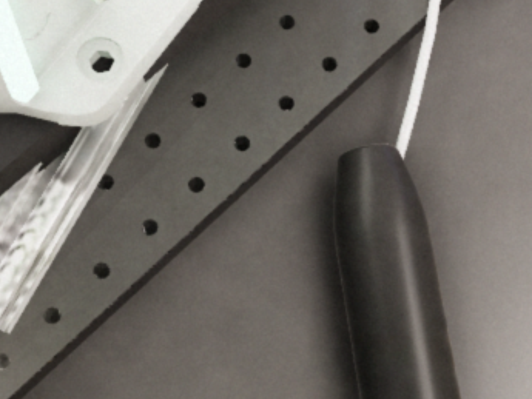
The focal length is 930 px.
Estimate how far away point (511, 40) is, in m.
0.421
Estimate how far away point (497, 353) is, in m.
0.395
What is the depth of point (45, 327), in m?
0.360
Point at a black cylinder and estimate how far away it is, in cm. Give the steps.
Location: (389, 250)
Endpoints: (353, 349), (448, 332)
Size in the image = √((448 - 353)² + (349 - 332)²) = 97 px
True size ≈ 3.8 cm
Depth = focal length × true size / size in the image = 930 × 3.8 / 97 = 36.4 cm
